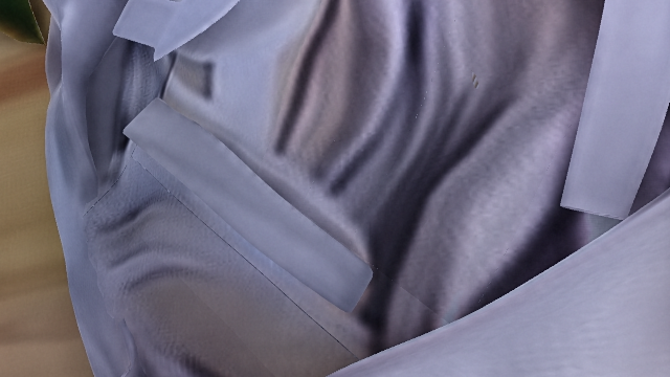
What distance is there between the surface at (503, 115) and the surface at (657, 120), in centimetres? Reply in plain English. Around 3.4 cm, point to point.
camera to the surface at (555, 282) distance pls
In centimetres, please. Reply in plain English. Close to 14.7 cm.
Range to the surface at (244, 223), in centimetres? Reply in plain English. 20.0 cm or so.
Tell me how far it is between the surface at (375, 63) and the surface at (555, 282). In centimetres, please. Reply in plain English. ~7.9 cm
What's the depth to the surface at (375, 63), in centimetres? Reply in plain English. The camera is 19.4 cm from the surface at (375, 63).
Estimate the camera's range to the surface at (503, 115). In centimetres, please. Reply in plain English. 17.3 cm, roughly.
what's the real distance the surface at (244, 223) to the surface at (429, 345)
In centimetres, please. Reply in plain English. Straight line: 7.2 cm.
